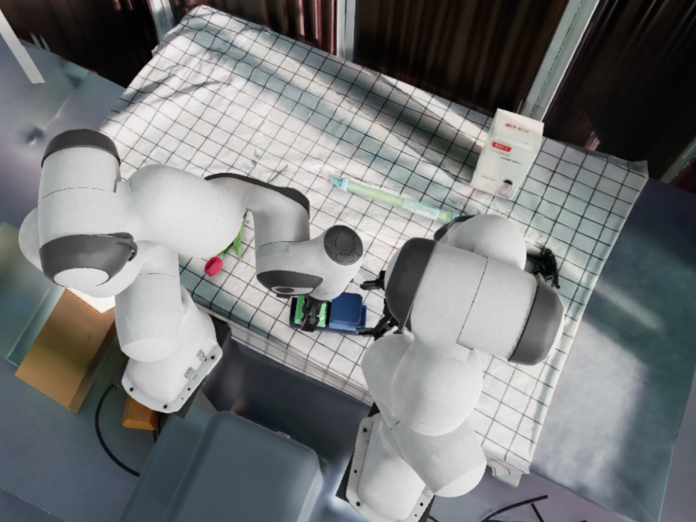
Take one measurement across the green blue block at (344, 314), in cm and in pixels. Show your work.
Physical size ≈ 7.8 cm
Endpoints: (343, 329), (348, 292)
Apparent size = √((348 − 343)² + (329 − 292)²) = 37 px
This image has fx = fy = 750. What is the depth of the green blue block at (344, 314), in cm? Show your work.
Depth = focal length × physical size ÷ apparent size = 750 × 7.8 ÷ 37 = 158.1 cm
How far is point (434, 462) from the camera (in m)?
1.094
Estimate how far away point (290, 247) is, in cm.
123.1
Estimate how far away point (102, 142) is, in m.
1.015
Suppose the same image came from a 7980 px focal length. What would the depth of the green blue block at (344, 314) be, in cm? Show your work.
Depth = focal length × physical size ÷ apparent size = 7980 × 7.8 ÷ 37 = 1682.3 cm
